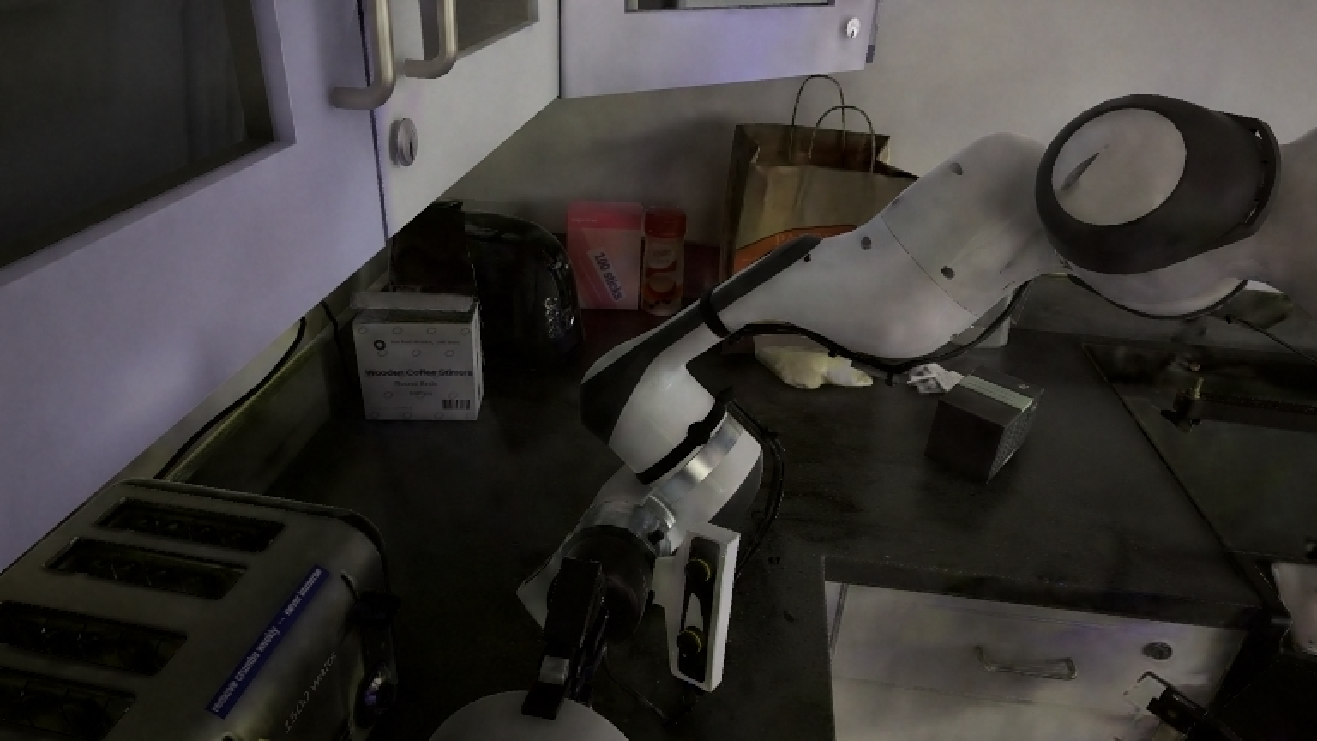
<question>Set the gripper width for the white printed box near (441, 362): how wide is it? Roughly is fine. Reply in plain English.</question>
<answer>Side to side, the width of the white printed box near (441, 362) is about 15 centimetres.</answer>
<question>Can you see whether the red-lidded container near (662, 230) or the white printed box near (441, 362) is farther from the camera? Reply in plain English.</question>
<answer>Seen from the camera, of the red-lidded container near (662, 230) and the white printed box near (441, 362) the further one is the red-lidded container.</answer>
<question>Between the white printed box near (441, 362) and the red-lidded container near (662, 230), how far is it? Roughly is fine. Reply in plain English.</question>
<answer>The actual distance between the red-lidded container near (662, 230) and the white printed box near (441, 362) is close to 44 centimetres.</answer>
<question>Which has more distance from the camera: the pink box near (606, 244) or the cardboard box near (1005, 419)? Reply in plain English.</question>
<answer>Of the cardboard box near (1005, 419) and the pink box near (606, 244), the one sitting further away is the pink box.</answer>
